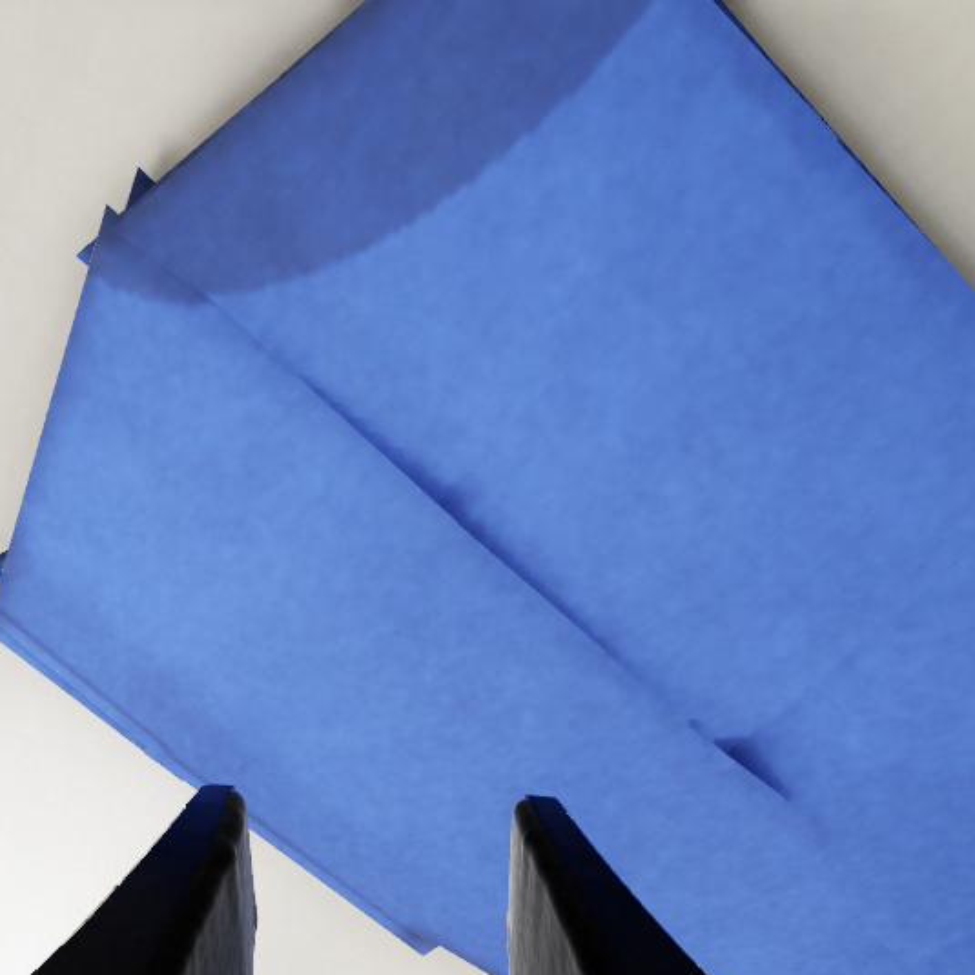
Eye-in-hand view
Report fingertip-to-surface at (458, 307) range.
8.1 cm.
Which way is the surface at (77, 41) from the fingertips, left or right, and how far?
Left 4.9 cm.
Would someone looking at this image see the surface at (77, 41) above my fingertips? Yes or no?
Yes.
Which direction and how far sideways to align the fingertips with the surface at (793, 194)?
Right 5.7 cm.
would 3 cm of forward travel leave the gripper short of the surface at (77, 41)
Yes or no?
Yes.
